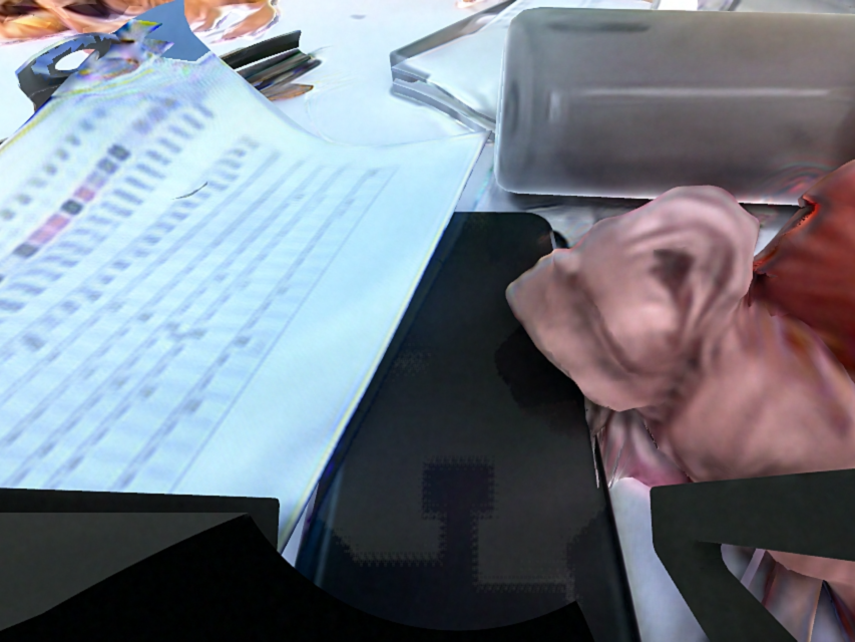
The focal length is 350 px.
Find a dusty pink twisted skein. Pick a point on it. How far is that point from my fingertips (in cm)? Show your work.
Where the fingertips would meet: at (464, 523), depth ≈ 8.3 cm
Dusty pink twisted skein: at (669, 263), depth ≈ 9.0 cm
Ahead = object depth − fingertip depth = 9.0 − 8.3 = 0.7 cm
Right of the fingertips ≈ 5.3 cm
Down from the fingertips ≈ -6.3 cm
Distance = √(ahead² + right² + down²) = √(0.7² + 5.3² + (-6.3)²) = 8.3 cm
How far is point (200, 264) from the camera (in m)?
0.153
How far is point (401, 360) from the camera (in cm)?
11.7
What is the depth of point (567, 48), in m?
0.125
